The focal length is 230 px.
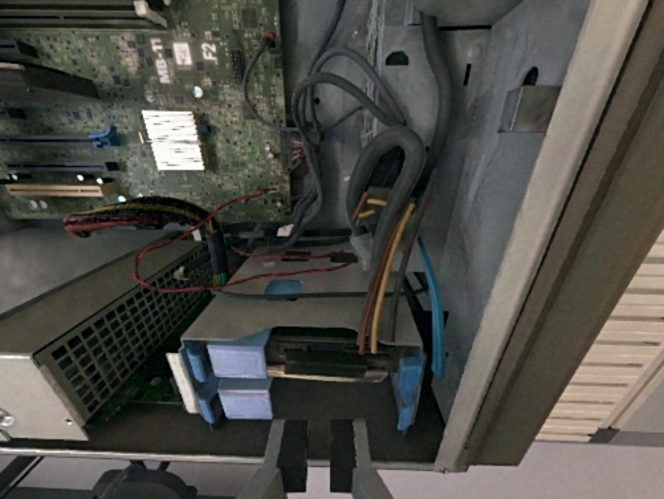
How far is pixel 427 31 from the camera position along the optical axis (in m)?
0.10

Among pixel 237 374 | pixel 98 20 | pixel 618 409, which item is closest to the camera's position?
pixel 237 374

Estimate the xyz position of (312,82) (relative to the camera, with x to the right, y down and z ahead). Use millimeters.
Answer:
(-9, -77, 106)

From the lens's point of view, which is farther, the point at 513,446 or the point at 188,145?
the point at 188,145

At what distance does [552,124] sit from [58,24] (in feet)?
0.99

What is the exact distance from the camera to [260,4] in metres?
0.16

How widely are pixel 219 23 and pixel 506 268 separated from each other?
0.24 meters

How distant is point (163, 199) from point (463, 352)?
0.674ft

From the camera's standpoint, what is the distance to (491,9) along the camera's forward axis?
0.09 metres

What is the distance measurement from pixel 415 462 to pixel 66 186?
0.33 m

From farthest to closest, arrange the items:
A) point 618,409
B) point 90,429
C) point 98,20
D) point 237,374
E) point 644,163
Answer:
point 618,409 → point 98,20 → point 90,429 → point 237,374 → point 644,163

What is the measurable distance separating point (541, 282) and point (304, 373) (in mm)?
98

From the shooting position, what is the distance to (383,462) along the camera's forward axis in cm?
11.4

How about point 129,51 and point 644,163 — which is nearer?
point 644,163

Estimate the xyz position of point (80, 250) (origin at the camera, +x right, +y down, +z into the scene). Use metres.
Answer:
(-0.214, 0.001, 0.194)

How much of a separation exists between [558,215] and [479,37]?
94mm

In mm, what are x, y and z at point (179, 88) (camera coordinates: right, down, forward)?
(-121, -128, 182)

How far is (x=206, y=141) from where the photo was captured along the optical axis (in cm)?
19.6

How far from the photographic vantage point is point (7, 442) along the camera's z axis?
4.88 inches

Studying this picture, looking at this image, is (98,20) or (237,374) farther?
(98,20)

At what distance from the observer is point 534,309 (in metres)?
0.08

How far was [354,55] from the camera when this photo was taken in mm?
108

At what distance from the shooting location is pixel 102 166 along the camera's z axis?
204mm
